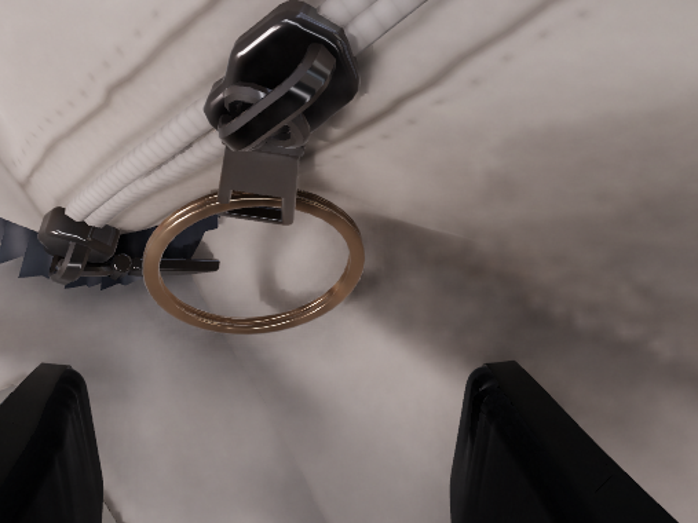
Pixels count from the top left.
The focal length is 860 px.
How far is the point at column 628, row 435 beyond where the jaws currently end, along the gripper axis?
Still 1.4 cm.
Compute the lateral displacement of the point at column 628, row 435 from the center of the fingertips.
4.7 cm to the right.
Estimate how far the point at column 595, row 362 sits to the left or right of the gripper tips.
Roughly 4.2 cm to the right for the point at column 595, row 362.
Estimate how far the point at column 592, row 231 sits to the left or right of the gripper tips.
Approximately 3.7 cm to the right.
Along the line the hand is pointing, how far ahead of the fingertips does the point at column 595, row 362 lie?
1.8 cm ahead.
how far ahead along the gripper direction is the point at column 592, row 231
Approx. 1.5 cm.
